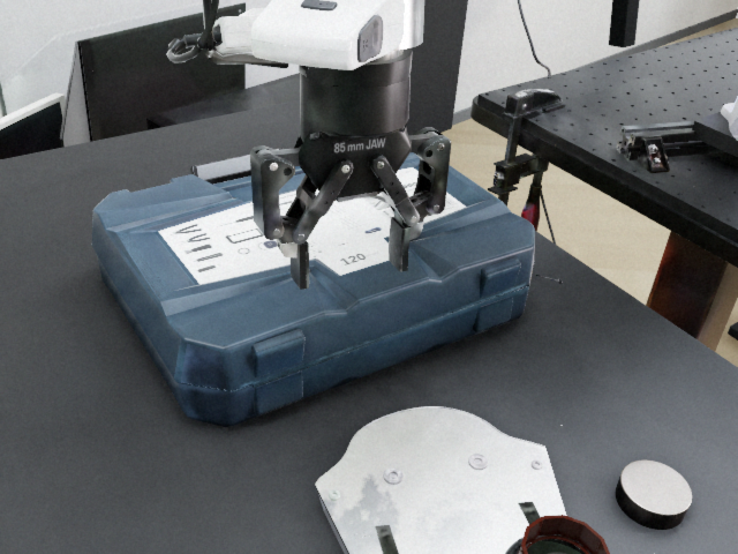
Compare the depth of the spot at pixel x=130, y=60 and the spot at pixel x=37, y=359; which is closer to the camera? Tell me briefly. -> Looks like the spot at pixel x=37, y=359.
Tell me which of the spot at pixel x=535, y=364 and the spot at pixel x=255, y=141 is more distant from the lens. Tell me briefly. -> The spot at pixel x=255, y=141 is the more distant one.
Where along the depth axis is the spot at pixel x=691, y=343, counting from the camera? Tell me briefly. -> The spot at pixel x=691, y=343 sits about 82 cm away.
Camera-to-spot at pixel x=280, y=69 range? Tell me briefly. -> It's 226 cm away.
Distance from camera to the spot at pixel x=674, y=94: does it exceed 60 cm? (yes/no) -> Yes.
